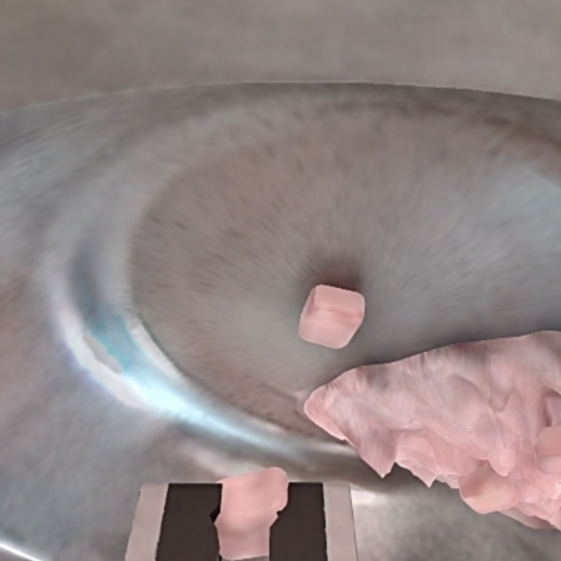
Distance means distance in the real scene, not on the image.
The Euclidean distance from the spot at (112, 337) to the spot at (430, 296) measures 0.115 m.
The depth of the spot at (174, 216) is 0.165 m.
Measured from the camera, the spot at (112, 337) is 0.211 m away.
Depth-wise, of the spot at (492, 152) and the spot at (232, 395), the nearer is the spot at (492, 152).
The distance between the camera and the spot at (430, 296) comes out to 0.170 m.
